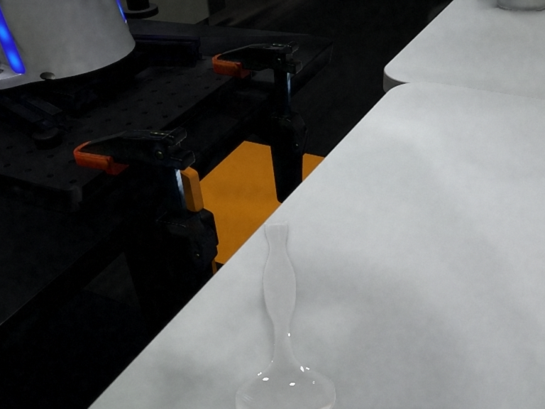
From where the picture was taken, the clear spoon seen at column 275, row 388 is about 12.9 inches away.
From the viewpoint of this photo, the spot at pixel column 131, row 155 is 17.2 inches away.
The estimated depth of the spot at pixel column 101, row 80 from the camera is 21.6 inches.
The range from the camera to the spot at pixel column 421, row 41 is 32.8 inches.
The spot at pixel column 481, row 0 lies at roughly 38.9 inches from the camera.
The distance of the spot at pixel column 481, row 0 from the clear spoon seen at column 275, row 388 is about 35.7 inches.
